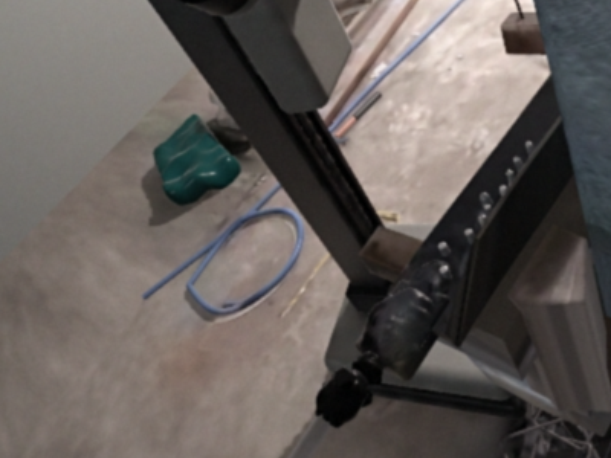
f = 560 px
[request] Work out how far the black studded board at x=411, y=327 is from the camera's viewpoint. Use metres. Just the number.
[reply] 0.387
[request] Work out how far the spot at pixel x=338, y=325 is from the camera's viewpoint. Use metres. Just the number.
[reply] 1.464
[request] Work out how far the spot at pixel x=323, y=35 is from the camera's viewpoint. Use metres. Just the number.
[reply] 0.890
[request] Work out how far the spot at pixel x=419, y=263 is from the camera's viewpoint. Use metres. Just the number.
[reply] 0.432
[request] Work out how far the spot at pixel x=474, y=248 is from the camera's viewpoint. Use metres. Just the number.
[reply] 0.367
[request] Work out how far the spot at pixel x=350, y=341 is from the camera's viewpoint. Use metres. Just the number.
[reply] 1.412
